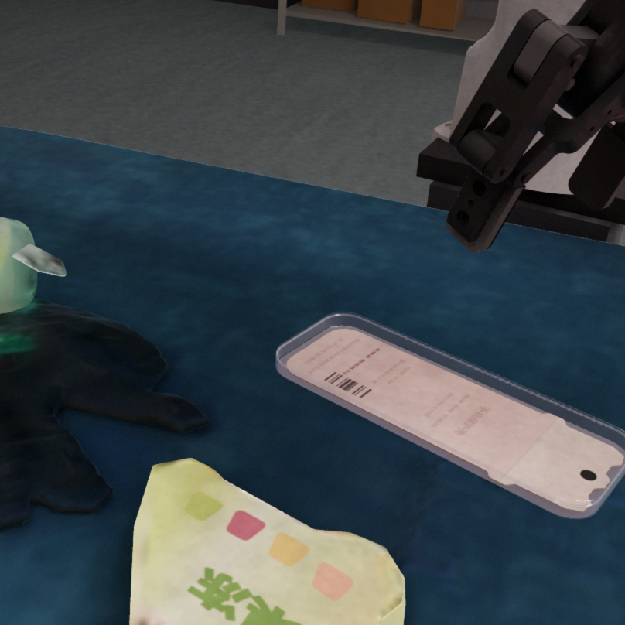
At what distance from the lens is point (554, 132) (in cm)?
35.2

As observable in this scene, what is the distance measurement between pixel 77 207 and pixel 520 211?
0.331 metres

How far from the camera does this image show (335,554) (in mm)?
342

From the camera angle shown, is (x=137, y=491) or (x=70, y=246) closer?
(x=137, y=491)

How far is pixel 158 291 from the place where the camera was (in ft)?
1.796

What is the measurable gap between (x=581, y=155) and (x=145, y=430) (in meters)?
0.412

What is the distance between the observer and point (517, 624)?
35.1cm

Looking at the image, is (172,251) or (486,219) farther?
(172,251)

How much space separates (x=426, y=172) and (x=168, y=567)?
0.476 metres

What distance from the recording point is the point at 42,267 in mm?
447

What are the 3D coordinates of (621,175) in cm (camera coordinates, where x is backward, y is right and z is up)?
(-43.1, 14.4, 6.4)

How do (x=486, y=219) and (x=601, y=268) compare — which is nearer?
(x=486, y=219)

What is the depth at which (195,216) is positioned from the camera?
0.642m

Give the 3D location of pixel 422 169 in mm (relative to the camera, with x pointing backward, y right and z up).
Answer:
(-736, 89, 115)

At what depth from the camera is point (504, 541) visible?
1.273 feet

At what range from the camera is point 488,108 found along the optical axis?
344 mm

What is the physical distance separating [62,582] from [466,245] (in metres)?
0.212

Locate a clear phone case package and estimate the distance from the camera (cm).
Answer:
[416,387], 46.1 cm
